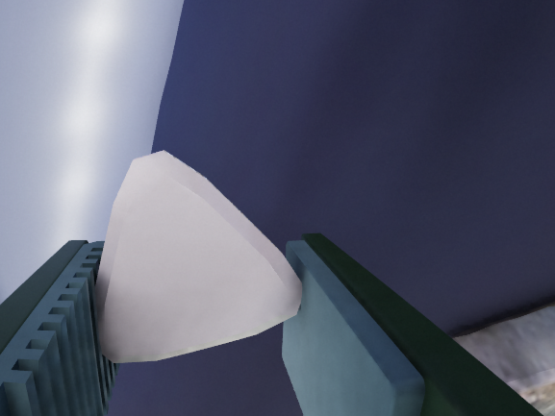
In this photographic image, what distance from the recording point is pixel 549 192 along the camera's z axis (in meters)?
0.153

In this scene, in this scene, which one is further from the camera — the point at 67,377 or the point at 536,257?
the point at 536,257

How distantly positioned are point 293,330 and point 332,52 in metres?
0.088

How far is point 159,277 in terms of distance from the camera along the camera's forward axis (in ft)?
0.201

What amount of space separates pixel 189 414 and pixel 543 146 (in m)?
0.231

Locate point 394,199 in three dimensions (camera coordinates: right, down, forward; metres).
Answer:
(0.041, -0.003, 0.159)

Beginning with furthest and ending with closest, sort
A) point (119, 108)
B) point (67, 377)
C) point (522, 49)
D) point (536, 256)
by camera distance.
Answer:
1. point (536, 256)
2. point (119, 108)
3. point (522, 49)
4. point (67, 377)

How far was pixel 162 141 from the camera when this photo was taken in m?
0.152

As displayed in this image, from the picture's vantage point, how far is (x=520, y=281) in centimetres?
17.8

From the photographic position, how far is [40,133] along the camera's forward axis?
15.6 centimetres

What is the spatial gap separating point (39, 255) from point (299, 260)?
167 millimetres

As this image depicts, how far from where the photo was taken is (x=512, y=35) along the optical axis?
0.123 m

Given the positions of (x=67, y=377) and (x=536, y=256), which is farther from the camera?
(x=536, y=256)

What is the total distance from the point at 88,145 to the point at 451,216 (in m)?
0.134

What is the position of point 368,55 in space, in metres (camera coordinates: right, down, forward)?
(0.028, -0.044, 0.131)

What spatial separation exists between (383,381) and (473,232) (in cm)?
14.3

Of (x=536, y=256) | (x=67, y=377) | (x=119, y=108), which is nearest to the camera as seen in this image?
(x=67, y=377)

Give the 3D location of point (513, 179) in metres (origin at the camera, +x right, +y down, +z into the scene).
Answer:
(0.084, -0.009, 0.151)

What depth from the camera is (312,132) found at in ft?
0.481

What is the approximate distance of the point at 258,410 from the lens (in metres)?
0.246

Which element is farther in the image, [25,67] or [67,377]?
[25,67]

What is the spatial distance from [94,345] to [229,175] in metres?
0.103

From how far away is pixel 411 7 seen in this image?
12.2 centimetres
